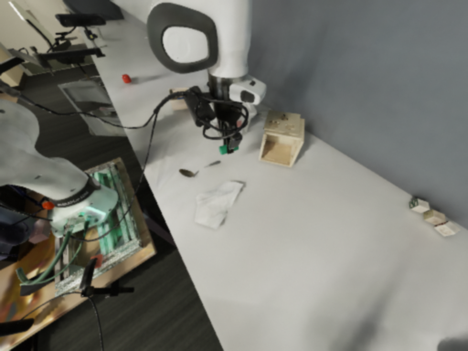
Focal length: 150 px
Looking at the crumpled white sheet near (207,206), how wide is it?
Around 11.8cm across.
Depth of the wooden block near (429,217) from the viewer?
The depth is 47.1cm.
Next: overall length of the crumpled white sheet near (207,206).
Around 18.0cm long.
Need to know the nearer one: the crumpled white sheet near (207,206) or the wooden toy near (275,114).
Pretty sure it's the crumpled white sheet.
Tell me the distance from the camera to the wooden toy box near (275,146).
It's 67.9cm away.
